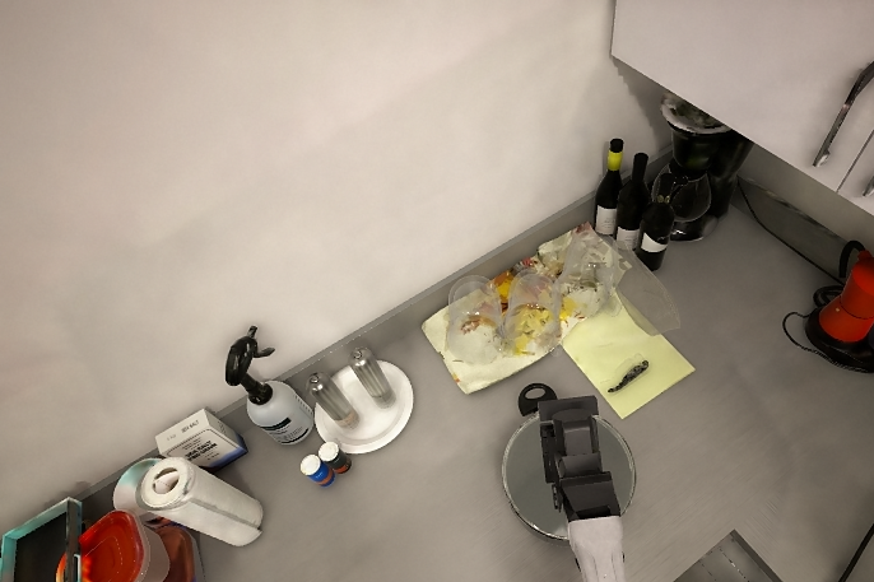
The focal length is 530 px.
Input: Set the gripper width for the yellow paper near [618, 343]: how wide is it in centimetres?
Output: about 23.8 centimetres
Input: How far is the clear cup near [474, 308] away from the red moka pot near [850, 315] in centimetres?
Output: about 78.3 centimetres
Input: Find the distance between the clear cup near [474, 308] and the camera. (in centimetres)
Output: about 109.8 centimetres
